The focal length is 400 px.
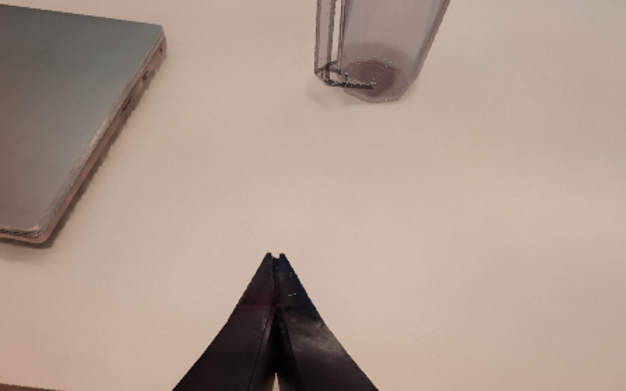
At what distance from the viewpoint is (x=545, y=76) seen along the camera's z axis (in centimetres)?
39.9

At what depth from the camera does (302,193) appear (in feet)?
0.93

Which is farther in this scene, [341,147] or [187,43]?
[187,43]

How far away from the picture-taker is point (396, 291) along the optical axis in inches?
9.53

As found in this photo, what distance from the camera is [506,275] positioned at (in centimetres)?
25.7

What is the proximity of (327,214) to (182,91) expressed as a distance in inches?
6.81

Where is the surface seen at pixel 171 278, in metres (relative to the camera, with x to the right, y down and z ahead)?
(-0.087, 0.052, 0.231)

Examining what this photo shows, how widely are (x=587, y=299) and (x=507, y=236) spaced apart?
56 millimetres

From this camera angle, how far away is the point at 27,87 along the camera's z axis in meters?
0.29

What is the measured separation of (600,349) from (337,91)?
25.9cm

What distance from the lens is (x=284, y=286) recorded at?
0.10m

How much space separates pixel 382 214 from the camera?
27.8 cm

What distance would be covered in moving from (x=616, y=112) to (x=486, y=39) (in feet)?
0.44

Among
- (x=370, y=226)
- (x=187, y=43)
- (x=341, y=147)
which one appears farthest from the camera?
(x=187, y=43)

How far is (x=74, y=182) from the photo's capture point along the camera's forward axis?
25.1 cm

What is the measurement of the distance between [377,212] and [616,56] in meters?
0.32

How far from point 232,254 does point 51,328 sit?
0.11 meters

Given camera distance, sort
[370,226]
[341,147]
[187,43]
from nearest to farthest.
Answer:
[370,226], [341,147], [187,43]

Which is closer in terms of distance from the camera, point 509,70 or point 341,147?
point 341,147

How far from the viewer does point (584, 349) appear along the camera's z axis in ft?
0.76

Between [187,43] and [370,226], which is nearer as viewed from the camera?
[370,226]

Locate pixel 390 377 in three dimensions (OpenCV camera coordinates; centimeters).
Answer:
(4.0, 9.8, 20.9)

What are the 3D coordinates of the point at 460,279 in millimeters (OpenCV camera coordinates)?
(89, 54, 252)
